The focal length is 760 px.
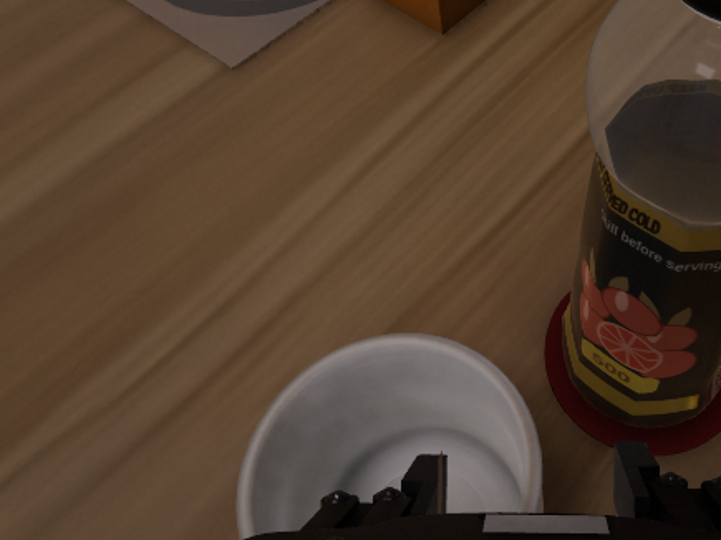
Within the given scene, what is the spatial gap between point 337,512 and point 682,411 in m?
0.189

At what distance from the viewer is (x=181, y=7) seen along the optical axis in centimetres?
50.3

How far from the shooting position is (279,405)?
0.828ft

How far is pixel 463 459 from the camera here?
1.048 feet

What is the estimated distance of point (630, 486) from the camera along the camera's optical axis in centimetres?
14.9

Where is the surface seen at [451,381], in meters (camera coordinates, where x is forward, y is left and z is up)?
(0.269, -0.033, -0.039)

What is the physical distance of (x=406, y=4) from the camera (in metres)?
0.460

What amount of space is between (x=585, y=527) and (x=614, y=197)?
111 mm

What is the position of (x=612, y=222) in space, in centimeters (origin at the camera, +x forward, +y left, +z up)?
(21.4, -7.4, 1.4)

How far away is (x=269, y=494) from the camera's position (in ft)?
0.832

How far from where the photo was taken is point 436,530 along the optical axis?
0.411 feet

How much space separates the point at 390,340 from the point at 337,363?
1.8 cm

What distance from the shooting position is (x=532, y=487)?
0.730 ft

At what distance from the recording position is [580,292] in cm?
27.4

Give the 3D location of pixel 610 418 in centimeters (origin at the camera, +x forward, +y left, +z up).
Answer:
(31.7, -10.8, -6.4)

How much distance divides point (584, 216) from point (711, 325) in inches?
2.20
